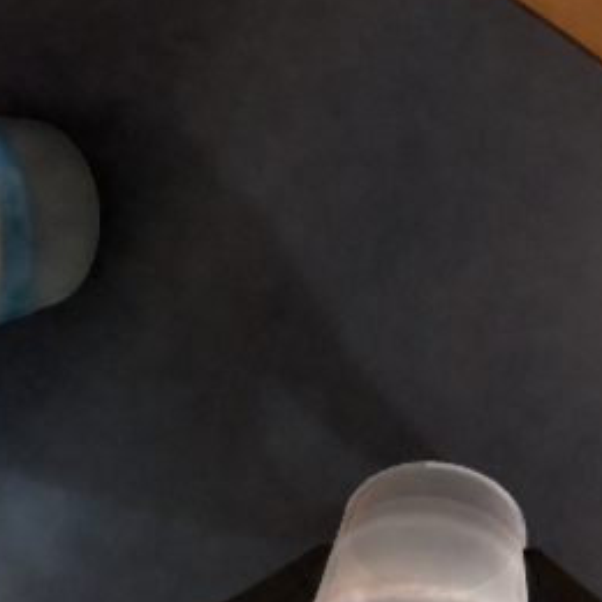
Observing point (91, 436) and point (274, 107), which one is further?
point (91, 436)

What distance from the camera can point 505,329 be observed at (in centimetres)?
9.5

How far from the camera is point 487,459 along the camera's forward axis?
10.2 cm

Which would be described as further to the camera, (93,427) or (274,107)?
(93,427)

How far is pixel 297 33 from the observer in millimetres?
92

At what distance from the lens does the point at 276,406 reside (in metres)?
0.110

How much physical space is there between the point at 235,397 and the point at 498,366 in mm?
49

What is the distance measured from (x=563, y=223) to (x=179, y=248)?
6.8 cm

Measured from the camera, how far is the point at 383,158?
0.306 feet

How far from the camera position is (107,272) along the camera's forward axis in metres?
0.113

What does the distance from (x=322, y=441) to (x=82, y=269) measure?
55 mm

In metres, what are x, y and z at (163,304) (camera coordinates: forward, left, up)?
(0.111, 0.027, -0.001)

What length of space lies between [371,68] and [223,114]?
1.09 inches

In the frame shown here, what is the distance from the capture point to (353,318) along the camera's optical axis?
0.333 ft

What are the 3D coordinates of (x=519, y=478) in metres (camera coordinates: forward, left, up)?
(0.101, -0.038, -0.035)

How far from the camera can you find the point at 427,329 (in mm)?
98
